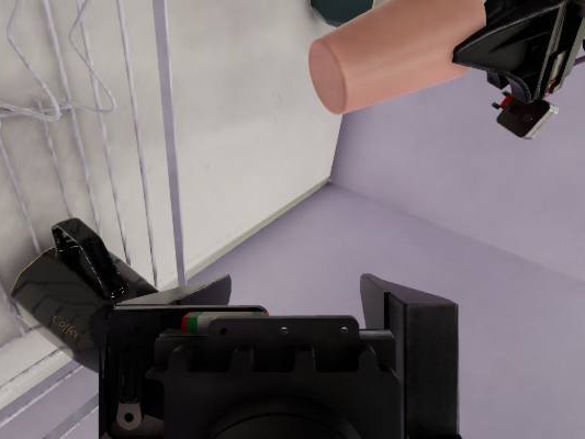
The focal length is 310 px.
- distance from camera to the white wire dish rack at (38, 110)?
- The white wire dish rack at (38, 110) sits about 0.238 m away.
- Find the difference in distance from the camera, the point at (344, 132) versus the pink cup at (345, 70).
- The point at (344, 132) is farther by 0.634 m.
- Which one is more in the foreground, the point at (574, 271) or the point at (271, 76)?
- I'd say the point at (271, 76).
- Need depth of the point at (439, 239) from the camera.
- Depth: 0.753 m.
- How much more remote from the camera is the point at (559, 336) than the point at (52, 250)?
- 0.249 m.
